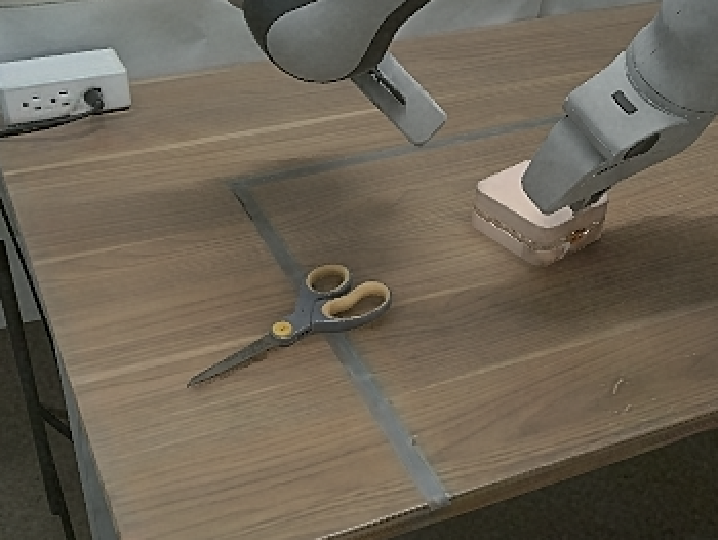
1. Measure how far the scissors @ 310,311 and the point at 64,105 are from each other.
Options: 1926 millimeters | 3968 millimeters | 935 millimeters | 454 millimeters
454 millimeters
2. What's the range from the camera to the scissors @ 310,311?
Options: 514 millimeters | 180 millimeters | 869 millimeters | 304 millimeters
869 millimeters
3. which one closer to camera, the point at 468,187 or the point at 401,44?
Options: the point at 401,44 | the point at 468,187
the point at 468,187
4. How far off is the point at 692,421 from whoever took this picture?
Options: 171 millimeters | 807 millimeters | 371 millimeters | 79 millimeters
807 millimeters
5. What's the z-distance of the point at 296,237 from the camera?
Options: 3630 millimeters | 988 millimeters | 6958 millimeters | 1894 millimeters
988 millimeters
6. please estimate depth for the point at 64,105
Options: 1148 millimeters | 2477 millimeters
1148 millimeters
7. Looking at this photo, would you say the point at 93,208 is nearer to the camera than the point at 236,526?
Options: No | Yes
No
